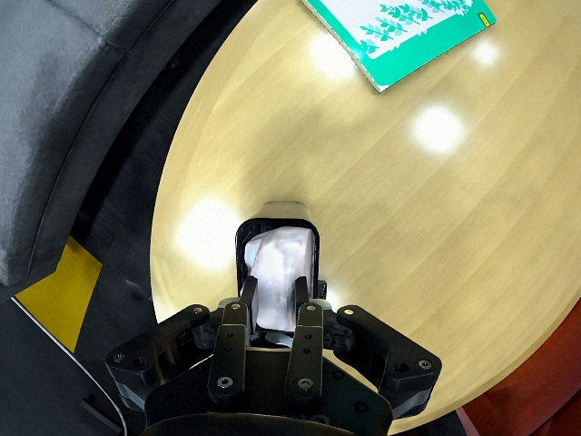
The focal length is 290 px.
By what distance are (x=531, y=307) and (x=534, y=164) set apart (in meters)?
0.242

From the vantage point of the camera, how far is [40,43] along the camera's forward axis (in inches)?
13.97

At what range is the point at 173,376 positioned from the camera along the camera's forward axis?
111mm

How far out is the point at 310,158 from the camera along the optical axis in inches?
12.02

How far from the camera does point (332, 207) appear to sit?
1.036 feet

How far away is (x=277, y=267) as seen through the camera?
0.566 feet

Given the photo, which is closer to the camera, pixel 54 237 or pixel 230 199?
pixel 230 199

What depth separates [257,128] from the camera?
298 millimetres

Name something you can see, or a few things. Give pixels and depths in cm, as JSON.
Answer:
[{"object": "sofa", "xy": [123, 90], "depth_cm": 54.7}]

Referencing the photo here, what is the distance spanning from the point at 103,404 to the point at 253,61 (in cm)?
172.7

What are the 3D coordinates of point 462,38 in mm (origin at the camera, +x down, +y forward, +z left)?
(-222, 261, -213)

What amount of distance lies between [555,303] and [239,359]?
0.582 m

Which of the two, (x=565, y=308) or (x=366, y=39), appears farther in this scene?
(x=565, y=308)

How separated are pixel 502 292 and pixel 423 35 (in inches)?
14.71

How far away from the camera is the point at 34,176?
1.426 ft

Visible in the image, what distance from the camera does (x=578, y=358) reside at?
20.46 inches

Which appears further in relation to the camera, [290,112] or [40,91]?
[40,91]

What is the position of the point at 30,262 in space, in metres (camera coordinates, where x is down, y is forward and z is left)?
(0.127, 0.568, 0.737)
